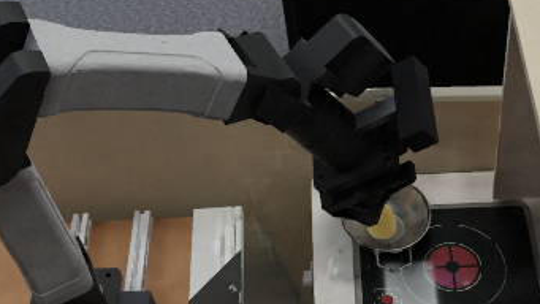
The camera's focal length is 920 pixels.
> I'd like the distance from the camera to the spot at pixel (330, 10). Answer in cm.
133.6 centimetres.
> I'd like the distance from the camera to the spot at pixel (404, 0). Answer in cm.
132.1 centimetres.
> I'd like the distance from the camera to the silver metal pan at (417, 220). Answer in cm.
102.8 centimetres.
